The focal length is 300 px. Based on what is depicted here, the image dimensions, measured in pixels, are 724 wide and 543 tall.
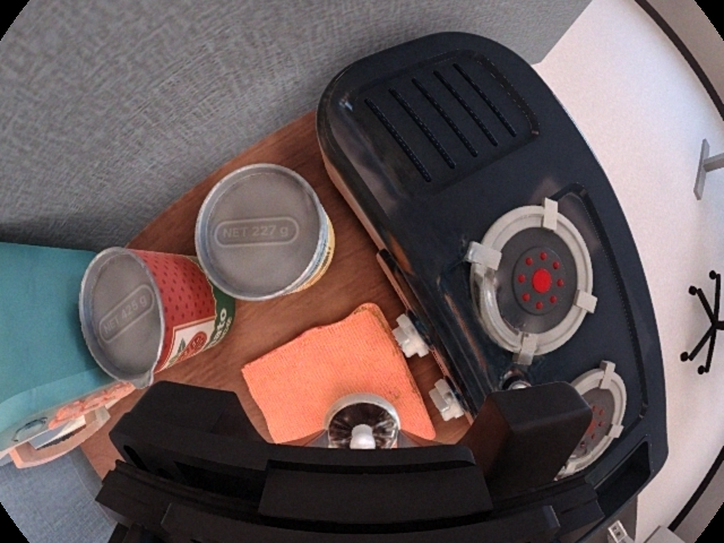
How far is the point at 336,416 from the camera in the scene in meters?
0.152

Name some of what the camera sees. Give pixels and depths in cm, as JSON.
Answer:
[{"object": "tomato sauce can", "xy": [126, 292], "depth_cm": 11.2}]

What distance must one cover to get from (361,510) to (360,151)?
14.5 cm

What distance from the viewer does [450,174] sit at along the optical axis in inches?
5.72

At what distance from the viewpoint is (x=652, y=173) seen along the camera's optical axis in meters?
0.908

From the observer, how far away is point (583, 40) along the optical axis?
0.917 metres

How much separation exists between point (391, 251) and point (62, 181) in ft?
0.621

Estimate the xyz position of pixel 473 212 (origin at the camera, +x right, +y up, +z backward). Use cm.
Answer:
(5.7, 3.0, -14.1)

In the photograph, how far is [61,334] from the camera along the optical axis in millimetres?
100

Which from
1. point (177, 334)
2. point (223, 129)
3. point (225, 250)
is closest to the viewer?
point (177, 334)

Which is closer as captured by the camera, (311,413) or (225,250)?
(225,250)

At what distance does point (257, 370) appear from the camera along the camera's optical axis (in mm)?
177

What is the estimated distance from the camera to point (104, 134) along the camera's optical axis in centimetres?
9.7

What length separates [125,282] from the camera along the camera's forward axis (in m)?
0.112

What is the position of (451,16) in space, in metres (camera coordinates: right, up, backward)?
(0.065, 0.184, -0.151)

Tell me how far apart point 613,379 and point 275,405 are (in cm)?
22.8

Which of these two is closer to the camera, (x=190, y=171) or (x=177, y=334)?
(x=177, y=334)

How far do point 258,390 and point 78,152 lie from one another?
0.180 meters
